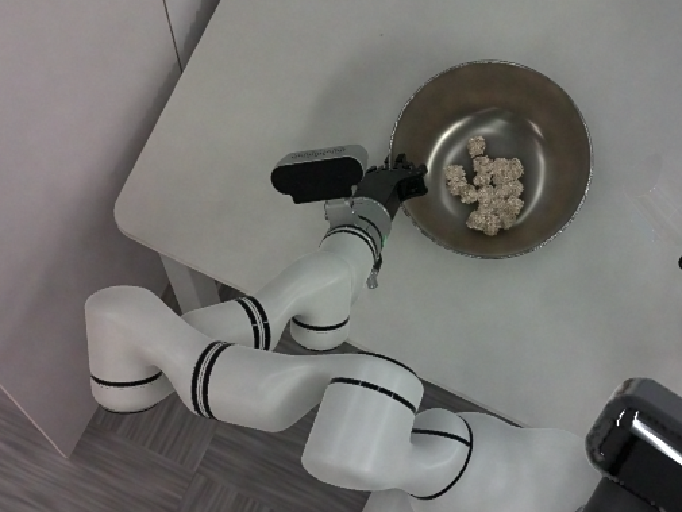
Measured in 3D, the distance from the spot at (405, 161) to the spot at (204, 319) is 0.44 meters.
The range from the camera to the spot at (674, 312) is 2.73 meters.
The image puts the spot at (405, 161) at a depth of 2.67 meters.
Checking the spot at (162, 38) against the spot at (254, 323), the farther from the camera turns out to be the spot at (162, 38).
The actual distance between the spot at (224, 133) and the spot at (674, 312) is close to 0.54 meters.
